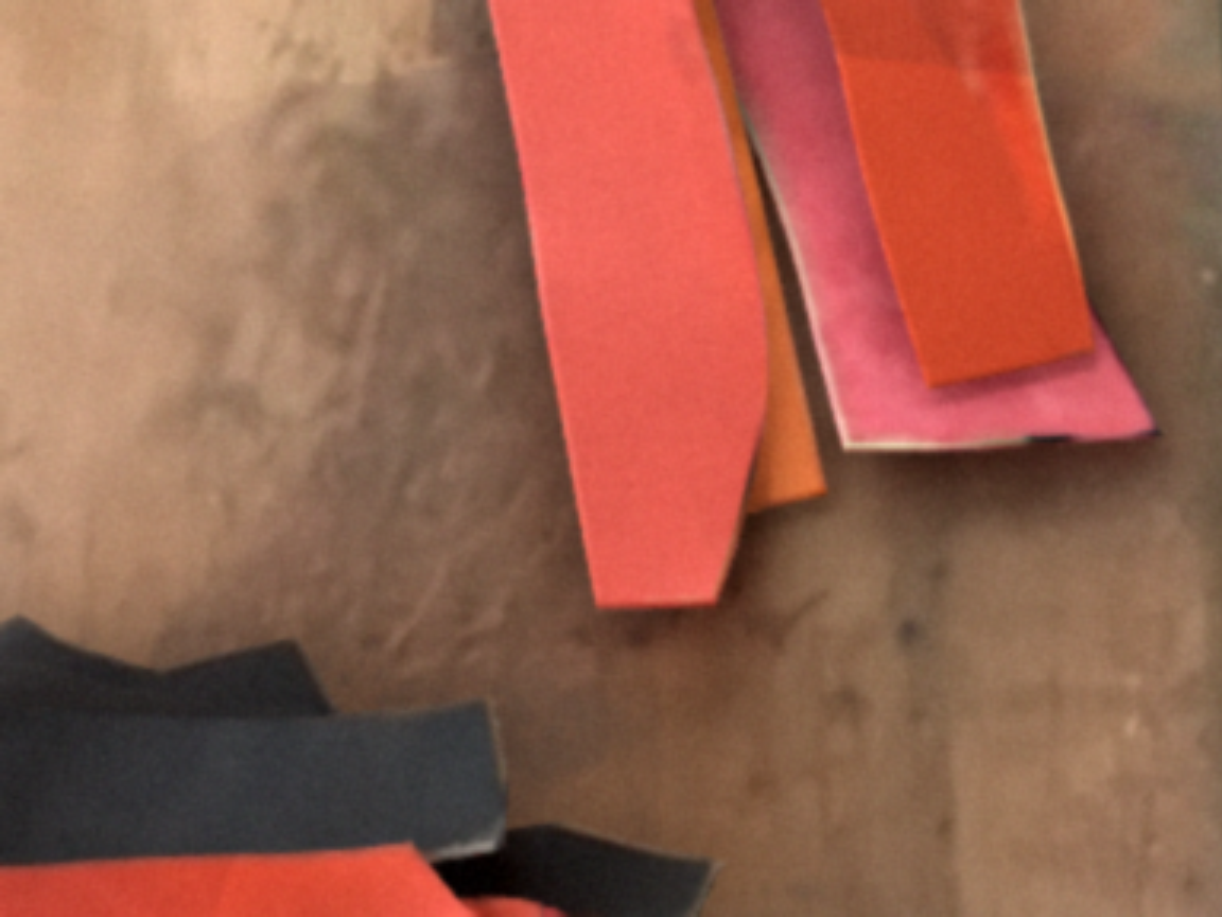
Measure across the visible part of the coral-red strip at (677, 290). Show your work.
Real size: about 3.8 cm
Edge pixels: (541, 314), (759, 276)
Size in the image = sqrt((759 - 541)^2 + (314 - 276)^2) = 221 px
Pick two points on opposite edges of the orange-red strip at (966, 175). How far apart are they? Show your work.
Real size: about 3.3 cm
Edge pixels: (869, 197), (1052, 156)
Size in the image = sqrt((1052 - 869)^2 + (197 - 156)^2) = 188 px
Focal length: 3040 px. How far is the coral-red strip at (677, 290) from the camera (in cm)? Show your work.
Depth = focal length * real size / size in the image = 3040 * 3.8 / 221 = 52.3 cm
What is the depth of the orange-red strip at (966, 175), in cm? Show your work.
Depth = focal length * real size / size in the image = 3040 * 3.3 / 188 = 53.4 cm
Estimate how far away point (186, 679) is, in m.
0.446
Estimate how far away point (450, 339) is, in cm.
50.9
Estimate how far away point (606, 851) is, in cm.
42.7
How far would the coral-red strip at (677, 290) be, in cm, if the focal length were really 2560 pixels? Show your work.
Depth = focal length * real size / size in the image = 2560 * 3.8 / 221 = 44.0 cm
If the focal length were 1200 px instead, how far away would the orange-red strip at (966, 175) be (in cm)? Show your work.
Depth = focal length * real size / size in the image = 1200 * 3.3 / 188 = 21.1 cm
